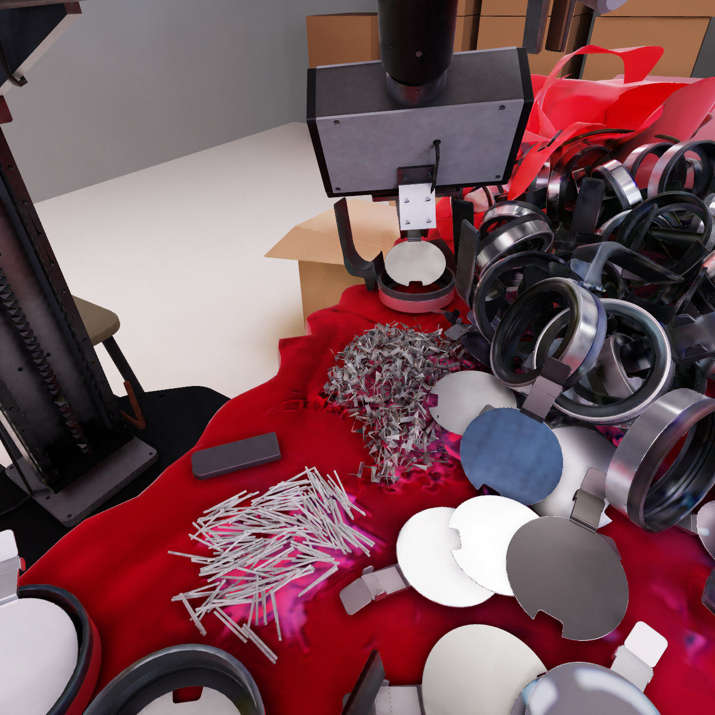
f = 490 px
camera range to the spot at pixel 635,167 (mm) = 471
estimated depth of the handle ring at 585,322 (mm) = 259
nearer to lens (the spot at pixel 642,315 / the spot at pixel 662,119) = spot at pixel 642,315
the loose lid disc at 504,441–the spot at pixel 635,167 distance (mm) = 357
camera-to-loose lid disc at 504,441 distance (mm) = 274
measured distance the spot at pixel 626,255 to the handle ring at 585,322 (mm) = 77
